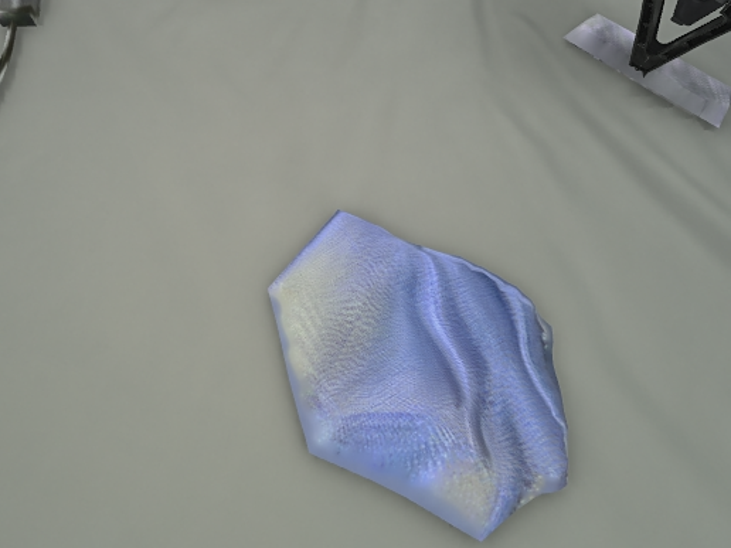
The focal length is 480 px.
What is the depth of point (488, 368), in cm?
22.9
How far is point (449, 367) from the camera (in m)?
0.224
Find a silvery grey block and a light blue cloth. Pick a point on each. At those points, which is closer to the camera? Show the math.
Silvery grey block: pixel (592, 37), depth ≈ 35.7 cm
Light blue cloth: pixel (391, 391), depth ≈ 21.8 cm
Depths: 21.8 < 35.7
Answer: light blue cloth
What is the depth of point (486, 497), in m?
0.197
